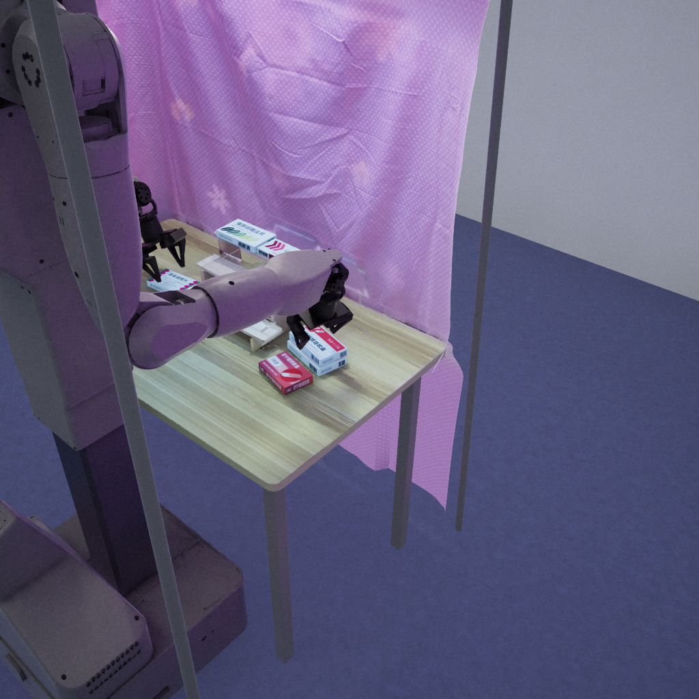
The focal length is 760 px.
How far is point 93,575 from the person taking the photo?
1661mm

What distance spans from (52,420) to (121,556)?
17.12 inches

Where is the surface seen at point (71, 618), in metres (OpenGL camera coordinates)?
(-0.586, -0.568, -1.603)

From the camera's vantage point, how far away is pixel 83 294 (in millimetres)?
1150

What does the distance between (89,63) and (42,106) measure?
0.282 ft

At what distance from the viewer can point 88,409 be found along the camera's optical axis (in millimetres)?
1475

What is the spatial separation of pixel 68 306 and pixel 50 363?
116 mm

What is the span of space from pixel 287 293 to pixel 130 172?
402 mm

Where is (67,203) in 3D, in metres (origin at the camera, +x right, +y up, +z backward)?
(-0.391, 0.202, -1.057)

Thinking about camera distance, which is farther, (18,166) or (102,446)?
(102,446)

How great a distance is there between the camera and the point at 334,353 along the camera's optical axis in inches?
68.40

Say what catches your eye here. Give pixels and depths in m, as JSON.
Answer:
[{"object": "red pill box", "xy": [287, 371], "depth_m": 1.715}]

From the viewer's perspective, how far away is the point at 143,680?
1.71 meters

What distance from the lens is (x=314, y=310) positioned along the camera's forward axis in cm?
160.3

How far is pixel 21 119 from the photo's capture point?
1124mm

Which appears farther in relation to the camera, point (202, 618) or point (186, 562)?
point (186, 562)

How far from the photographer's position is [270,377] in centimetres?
171.3

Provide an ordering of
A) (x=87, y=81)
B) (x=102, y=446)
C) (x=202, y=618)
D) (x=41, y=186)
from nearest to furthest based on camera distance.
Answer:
(x=87, y=81) < (x=41, y=186) < (x=102, y=446) < (x=202, y=618)
